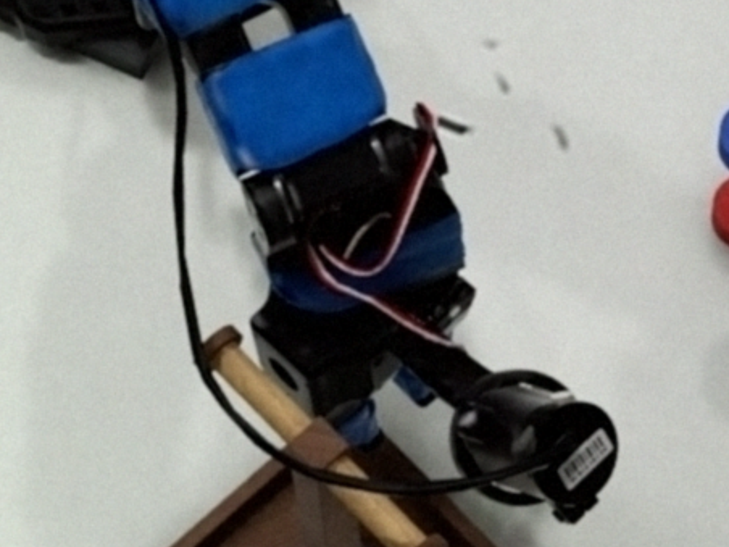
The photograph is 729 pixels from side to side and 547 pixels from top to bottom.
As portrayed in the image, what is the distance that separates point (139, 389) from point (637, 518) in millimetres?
184

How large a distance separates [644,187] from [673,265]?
0.03 m

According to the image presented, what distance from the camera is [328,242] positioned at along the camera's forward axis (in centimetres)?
141.4

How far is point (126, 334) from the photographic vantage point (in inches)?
63.18

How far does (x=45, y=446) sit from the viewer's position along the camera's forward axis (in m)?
1.59

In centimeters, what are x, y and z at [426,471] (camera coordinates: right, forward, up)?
(2.2, 158.2, -7.0)

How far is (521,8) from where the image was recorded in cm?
164.6

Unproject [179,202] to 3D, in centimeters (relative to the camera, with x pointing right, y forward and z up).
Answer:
(-5.8, 140.6, 2.2)

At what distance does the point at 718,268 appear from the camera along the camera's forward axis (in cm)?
160.7

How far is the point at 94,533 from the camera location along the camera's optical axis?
5.178ft

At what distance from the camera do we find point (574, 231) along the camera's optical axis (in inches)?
63.53

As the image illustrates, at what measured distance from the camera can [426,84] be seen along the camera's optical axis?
163.6cm

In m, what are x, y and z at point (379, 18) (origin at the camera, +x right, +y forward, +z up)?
(0.006, 1.646, 0.094)

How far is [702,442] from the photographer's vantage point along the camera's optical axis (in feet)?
5.19
